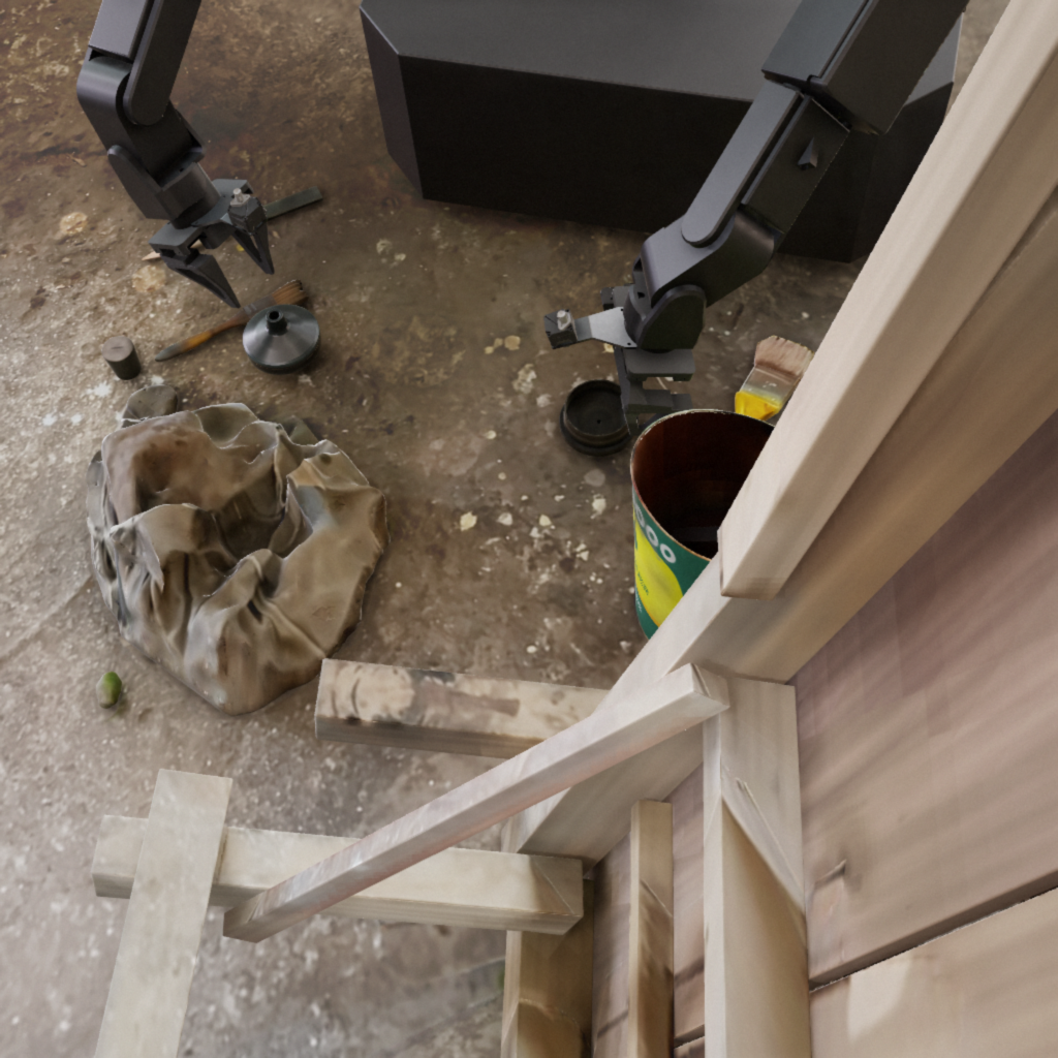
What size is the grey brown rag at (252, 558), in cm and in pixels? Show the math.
Real span ≈ 30.7 cm
Edges: (101, 446), (353, 633)
Span in the image = √((353 - 101)² + (633 - 446)²) = 314 px
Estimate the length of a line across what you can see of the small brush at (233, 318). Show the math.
Real span ≈ 16.3 cm
Edges: (165, 348), (302, 289)
Span in the image = √((302 - 165)² + (348 - 289)²) = 149 px
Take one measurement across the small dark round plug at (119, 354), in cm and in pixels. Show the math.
Real span ≈ 4.9 cm
Edges: (111, 337), (132, 379)
Span in the image = √((132 - 111)² + (379 - 337)²) = 47 px
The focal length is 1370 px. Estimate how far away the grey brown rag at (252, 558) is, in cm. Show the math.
Distance from the camera = focal length · real span / span in the image = 1370 · 30.7 / 314 = 133.9 cm
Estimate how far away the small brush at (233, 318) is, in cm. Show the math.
Distance from the camera = focal length · real span / span in the image = 1370 · 16.3 / 149 = 149.9 cm
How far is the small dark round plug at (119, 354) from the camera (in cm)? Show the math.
Distance from the camera = focal length · real span / span in the image = 1370 · 4.9 / 47 = 142.8 cm
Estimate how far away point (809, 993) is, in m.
0.70
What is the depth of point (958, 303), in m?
0.49
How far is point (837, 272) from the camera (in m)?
1.51
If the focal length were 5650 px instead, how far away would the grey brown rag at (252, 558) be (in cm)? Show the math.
Distance from the camera = focal length · real span / span in the image = 5650 · 30.7 / 314 = 552.4 cm
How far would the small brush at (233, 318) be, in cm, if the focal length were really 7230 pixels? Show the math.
Distance from the camera = focal length · real span / span in the image = 7230 · 16.3 / 149 = 790.9 cm
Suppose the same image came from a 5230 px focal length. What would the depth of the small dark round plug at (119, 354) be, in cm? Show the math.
Distance from the camera = focal length · real span / span in the image = 5230 · 4.9 / 47 = 545.3 cm
